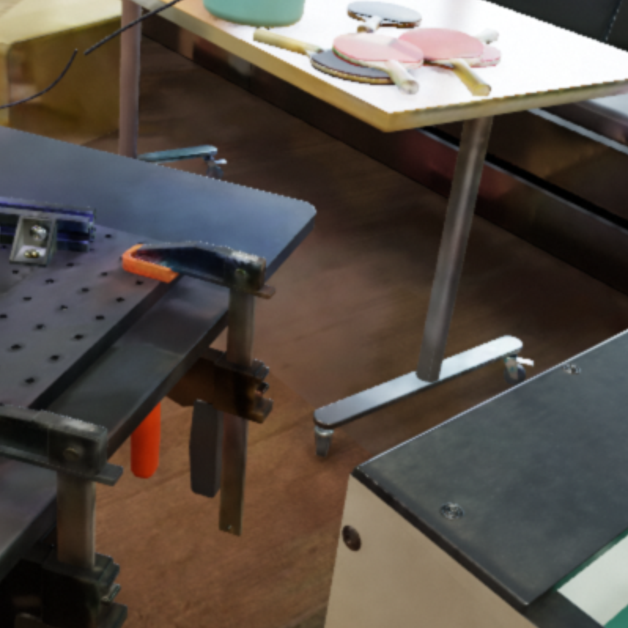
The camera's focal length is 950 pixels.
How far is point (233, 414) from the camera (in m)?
0.689
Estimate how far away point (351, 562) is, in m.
0.513
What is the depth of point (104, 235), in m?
0.697
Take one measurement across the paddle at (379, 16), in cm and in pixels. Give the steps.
Real size: about 14.2 cm
Edge pixels: (349, 16), (421, 16)
Size in pixels = 421 - 349 = 72 px
